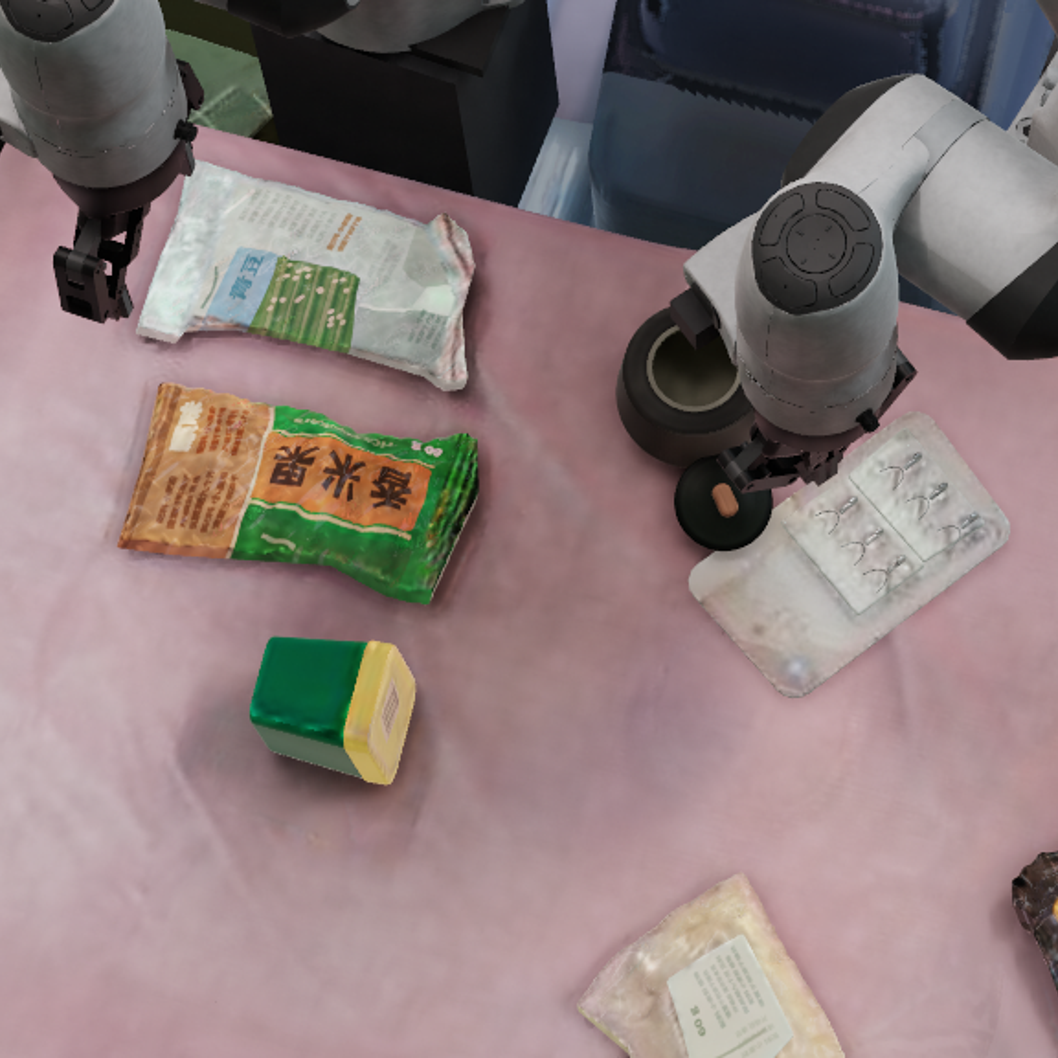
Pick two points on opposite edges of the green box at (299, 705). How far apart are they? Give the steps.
Physical size ≈ 6.0 cm
Endpoints: (251, 702), (348, 709)
Size in the image = sqrt((348 - 251)^2 + (709 - 702)^2) = 97 px
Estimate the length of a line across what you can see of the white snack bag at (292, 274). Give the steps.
Physical size ≈ 19.1 cm
Endpoints: (165, 247), (462, 311)
Size in the image = sqrt((462 - 165)^2 + (311 - 247)^2) = 304 px
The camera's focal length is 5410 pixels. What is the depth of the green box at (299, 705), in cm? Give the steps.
Distance = focal length * physical size / size in the image = 5410 * 6.0 / 97 = 334.6 cm
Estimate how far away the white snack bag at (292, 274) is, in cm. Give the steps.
Distance = focal length * physical size / size in the image = 5410 * 19.1 / 304 = 339.9 cm
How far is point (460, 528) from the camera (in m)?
3.269
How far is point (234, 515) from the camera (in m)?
3.276
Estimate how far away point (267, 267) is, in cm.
332.2
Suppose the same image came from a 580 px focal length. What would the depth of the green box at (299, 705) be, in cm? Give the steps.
Distance = focal length * physical size / size in the image = 580 * 6.0 / 97 = 35.9 cm
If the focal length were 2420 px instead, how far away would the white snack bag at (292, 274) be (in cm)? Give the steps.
Distance = focal length * physical size / size in the image = 2420 * 19.1 / 304 = 152.0 cm
